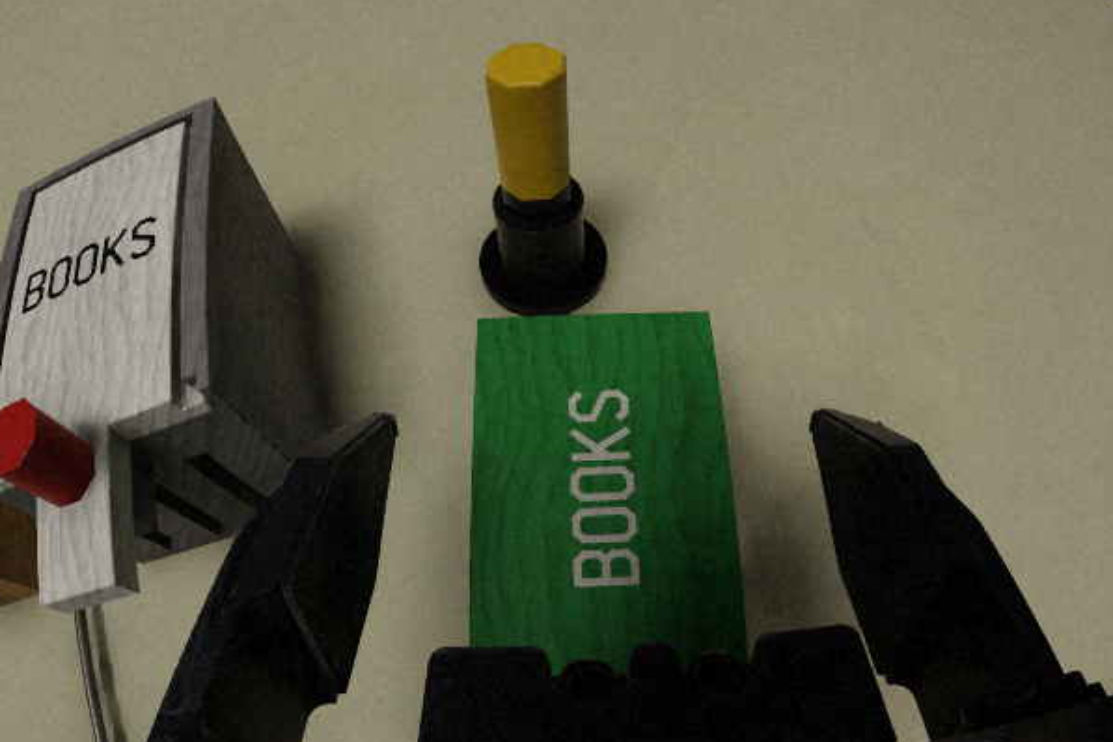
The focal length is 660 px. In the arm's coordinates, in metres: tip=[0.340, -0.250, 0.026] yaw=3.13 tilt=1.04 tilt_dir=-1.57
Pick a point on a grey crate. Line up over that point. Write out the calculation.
Grey crate: pixel (278, 407)
Spot straight below the gripper: (597, 470)
Offset right in the image ≈ -0.081 m
Offset up in the image ≈ 0.022 m
Image right, in the arm's axes = (cos(yaw), sin(yaw)) = (cos(3.13), sin(3.13)) = (-1.000, 0.012)
Image up, in the arm's axes = (-sin(yaw), cos(yaw)) = (-0.012, -1.000)
Move = offset right × image right + offset up × image up = -0.081 × (-1.000, 0.012) + 0.022 × (-0.012, -1.000) = (0.081, -0.023) m
New position = tip + move = (0.340, -0.250) + (0.081, -0.023) = (0.421, -0.273) m
Length of the move = √(0.081² + (-0.023)²) = 0.084 m
Already lined up (within 0.02 m)? 0.084 ≥ 0.02, so no
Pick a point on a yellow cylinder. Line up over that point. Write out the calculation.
Yellow cylinder: pixel (528, 179)
Spot straight below the gripper: (597, 470)
Offset right in the image ≈ -0.015 m
Offset up in the image ≈ 0.083 m
Image right, in the arm's axes = (cos(yaw), sin(yaw)) = (cos(3.13), sin(3.13)) = (-1.000, 0.012)
Image up, in the arm's axes = (-sin(yaw), cos(yaw)) = (-0.012, -1.000)
Move = offset right × image right + offset up × image up = -0.015 × (-1.000, 0.012) + 0.083 × (-0.012, -1.000) = (0.014, -0.083) m
New position = tip + move = (0.340, -0.250) + (0.014, -0.083) = (0.354, -0.333) m
Length of the move = √(0.014² + (-0.083)²) = 0.084 m
Already lined up (within 0.02 m)? 0.084 ≥ 0.02, so no
